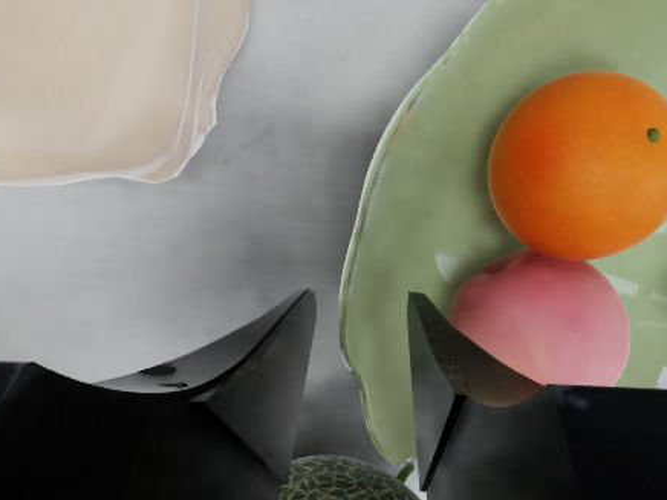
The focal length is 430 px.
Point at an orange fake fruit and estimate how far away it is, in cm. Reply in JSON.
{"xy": [591, 135], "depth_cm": 14.7}
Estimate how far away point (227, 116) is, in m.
0.16
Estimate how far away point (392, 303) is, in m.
0.20
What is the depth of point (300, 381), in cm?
13.4
